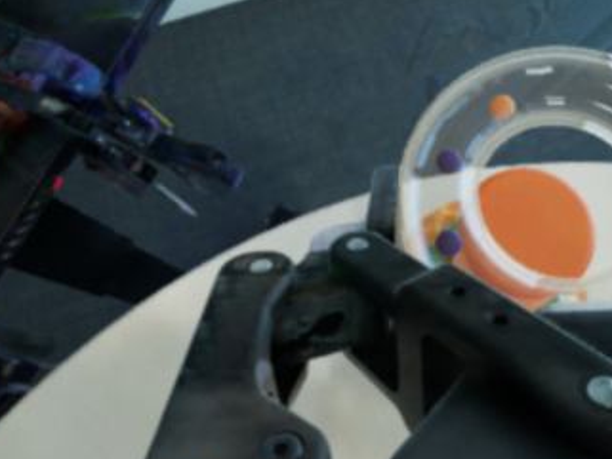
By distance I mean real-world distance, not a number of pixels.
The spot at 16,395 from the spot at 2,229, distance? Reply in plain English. roughly 13.3 centimetres
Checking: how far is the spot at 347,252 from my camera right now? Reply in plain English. The spot at 347,252 sits about 11.6 centimetres away.
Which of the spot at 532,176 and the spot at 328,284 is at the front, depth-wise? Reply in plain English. The spot at 328,284 is nearer the lens.
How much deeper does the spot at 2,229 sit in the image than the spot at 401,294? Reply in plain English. The spot at 2,229 is farther by 38.4 centimetres.
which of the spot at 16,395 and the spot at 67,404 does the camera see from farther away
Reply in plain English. The farther one is the spot at 16,395.
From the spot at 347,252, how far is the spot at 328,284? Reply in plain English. Just about 0.7 centimetres.
